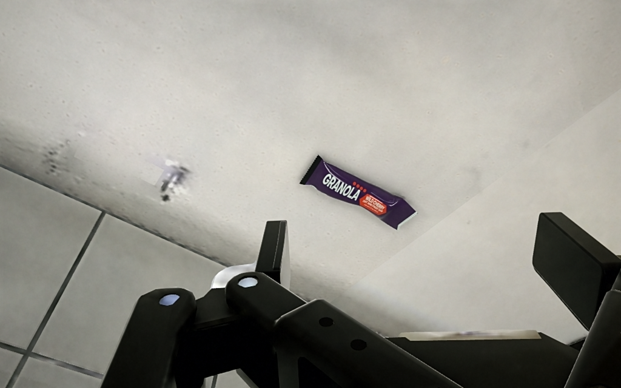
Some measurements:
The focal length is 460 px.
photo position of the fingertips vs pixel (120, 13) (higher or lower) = lower
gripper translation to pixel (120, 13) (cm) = left by 21.3, up by 7.7, forward by 30.1
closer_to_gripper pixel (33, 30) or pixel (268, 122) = pixel (268, 122)
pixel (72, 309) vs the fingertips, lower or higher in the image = lower
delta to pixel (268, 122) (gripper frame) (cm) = left by 8.3, down by 3.3, forward by 33.8
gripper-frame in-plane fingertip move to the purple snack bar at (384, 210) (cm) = right by 5.1, down by 14.2
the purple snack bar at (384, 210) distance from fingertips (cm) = 38.2
